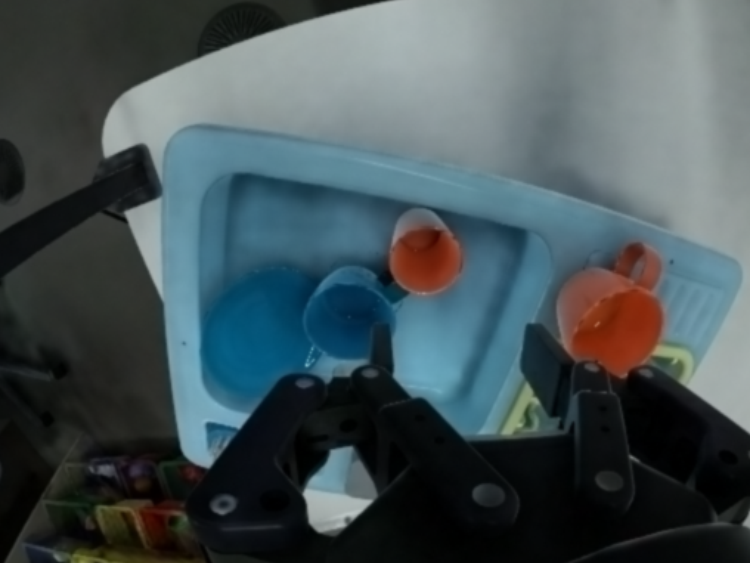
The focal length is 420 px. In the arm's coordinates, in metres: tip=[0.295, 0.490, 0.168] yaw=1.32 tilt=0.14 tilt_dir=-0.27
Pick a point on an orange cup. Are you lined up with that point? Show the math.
Orange cup: pixel (431, 268)
Going straight down, the gripper lands at: (426, 236)
Offset right in the image ~ 0.002 m
Offset up in the image ~ -0.011 m
Image right, in the arm's axes = (cos(yaw), sin(yaw)) = (cos(1.32), sin(1.32)) = (0.248, 0.969)
Image up, in the arm's axes = (-sin(yaw), cos(yaw)) = (-0.969, 0.248)
Move = offset right * image right + offset up * image up = 0.002 * (0.248, 0.969) + (-0.011) * (-0.969, 0.248) = (0.011, -0.001) m
Goal = tip + move = (0.295, 0.490) + (0.011, -0.001) = (0.306, 0.489) m
Length of the move = sqrt(0.011**2 + (-0.001)**2) = 0.011 m
Lined up (within 0.02 m)? 0.011 < 0.02, so yes
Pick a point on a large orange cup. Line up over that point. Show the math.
Large orange cup: pixel (604, 306)
Going straight down, the gripper lands at: (426, 236)
Offset right in the image ~ 0.105 m
Offset up in the image ~ -0.018 m
Image right, in the arm's axes = (cos(yaw), sin(yaw)) = (cos(1.32), sin(1.32)) = (0.248, 0.969)
Image up, in the arm's axes = (-sin(yaw), cos(yaw)) = (-0.969, 0.248)
Move = offset right * image right + offset up * image up = 0.105 * (0.248, 0.969) + (-0.018) * (-0.969, 0.248) = (0.043, 0.097) m
Goal = tip + move = (0.295, 0.490) + (0.043, 0.097) = (0.338, 0.587) m
Length of the move = sqrt(0.043**2 + 0.097**2) = 0.106 m
Lined up already (within 0.02 m)? 0.106 >= 0.02, so no
